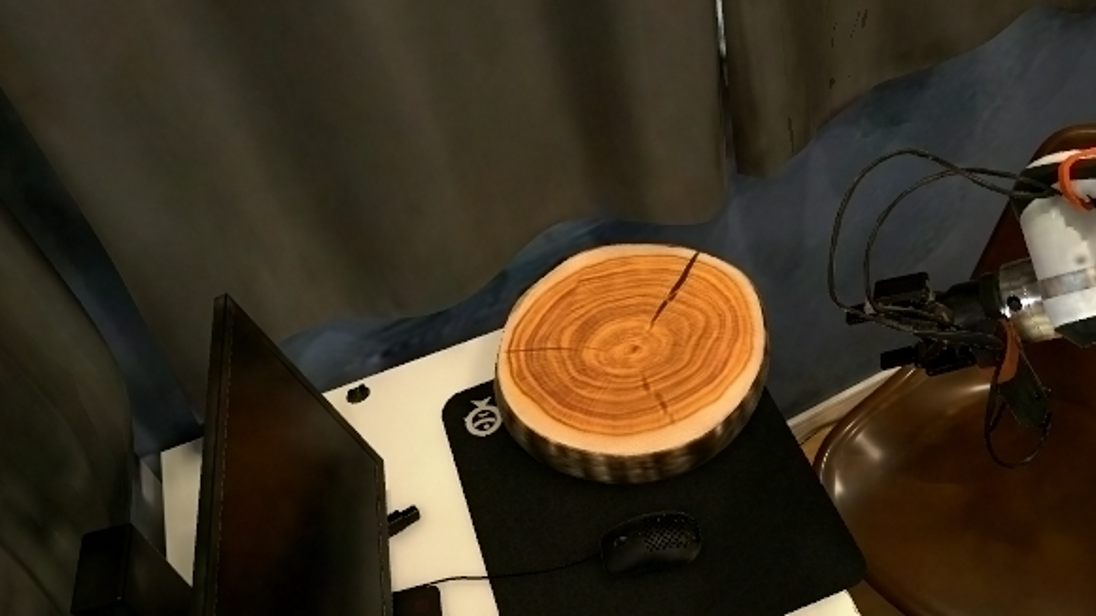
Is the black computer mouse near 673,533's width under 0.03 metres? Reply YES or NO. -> NO
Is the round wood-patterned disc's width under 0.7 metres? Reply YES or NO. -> YES
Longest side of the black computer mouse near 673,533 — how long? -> Measured end to end, the black computer mouse near 673,533 is approximately 0.12 metres.
